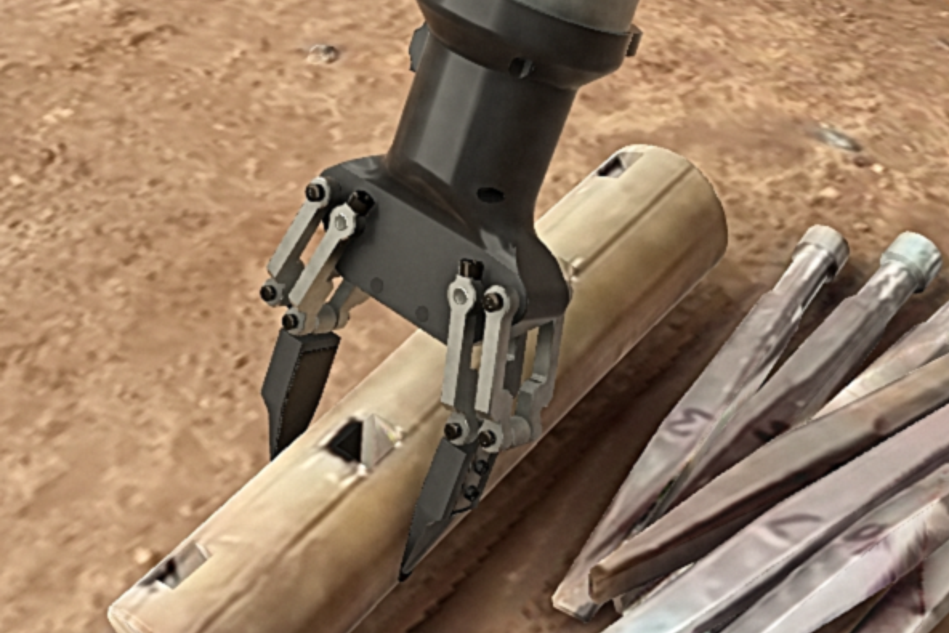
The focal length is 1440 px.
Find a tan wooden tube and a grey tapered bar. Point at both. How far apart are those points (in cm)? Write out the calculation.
Tan wooden tube: pixel (286, 576), depth ≈ 46.4 cm
Grey tapered bar: pixel (866, 568), depth ≈ 48.1 cm
Offset across the image ≈ 19.0 cm
Depth offset = 48.1 - 46.4 = 1.7 cm
Distance = √(offset across the image² + depth offset²) = √(19.0² + 1.7²) = 19.1 cm
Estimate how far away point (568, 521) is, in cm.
54.1
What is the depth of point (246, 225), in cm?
66.2
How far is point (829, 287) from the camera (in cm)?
60.4
